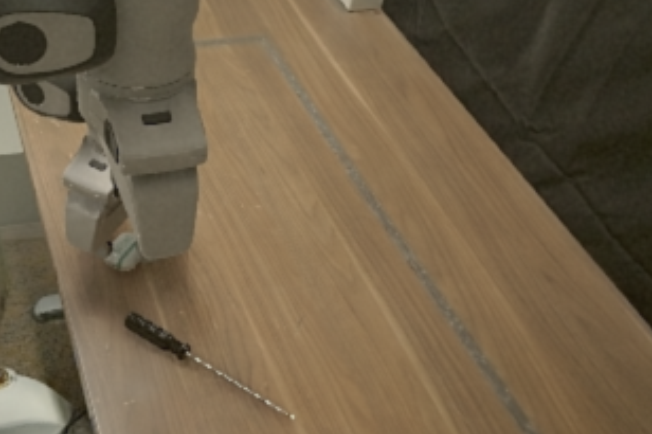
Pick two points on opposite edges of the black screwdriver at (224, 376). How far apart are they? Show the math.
Physical span ≈ 23.5 cm
Opposite edges: (126, 317), (293, 418)
Span in the image = √((293 − 126)² + (418 − 317)²) = 195 px
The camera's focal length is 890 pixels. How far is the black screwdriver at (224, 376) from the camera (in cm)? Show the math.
Depth = focal length × physical span / span in the image = 890 × 23.5 / 195 = 107.3 cm
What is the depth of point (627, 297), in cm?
123.6
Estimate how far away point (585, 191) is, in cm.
129.8
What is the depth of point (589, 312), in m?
1.20
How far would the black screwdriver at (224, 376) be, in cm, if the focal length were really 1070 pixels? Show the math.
Depth = focal length × physical span / span in the image = 1070 × 23.5 / 195 = 128.9 cm
